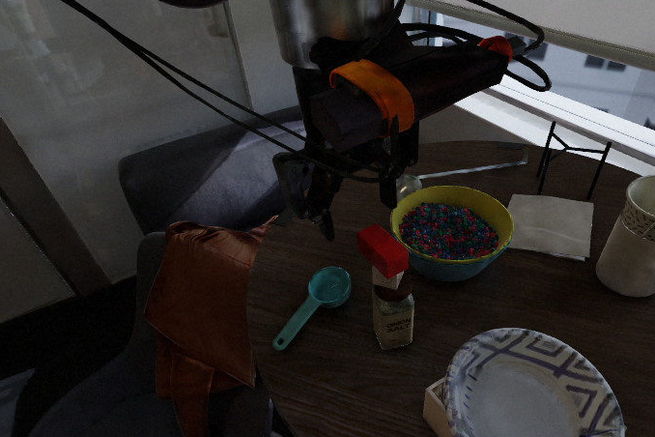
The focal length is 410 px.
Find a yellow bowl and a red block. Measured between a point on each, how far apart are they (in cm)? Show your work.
Yellow bowl: pixel (466, 198), depth ≈ 66.3 cm
Red block: pixel (378, 244), depth ≈ 44.7 cm
Offset across the image ≈ 18.0 cm
Depth offset = 66.3 − 44.7 = 21.6 cm
Straight-line distance = √(offset across the image² + depth offset²) = √(18.0² + 21.6²) = 28.1 cm
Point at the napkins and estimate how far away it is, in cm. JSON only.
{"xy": [566, 232], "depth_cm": 65.2}
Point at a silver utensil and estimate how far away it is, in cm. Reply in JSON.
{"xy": [413, 184], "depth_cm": 72.7}
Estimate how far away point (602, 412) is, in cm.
36.7
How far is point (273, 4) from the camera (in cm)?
27.7
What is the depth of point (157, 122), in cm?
180.4
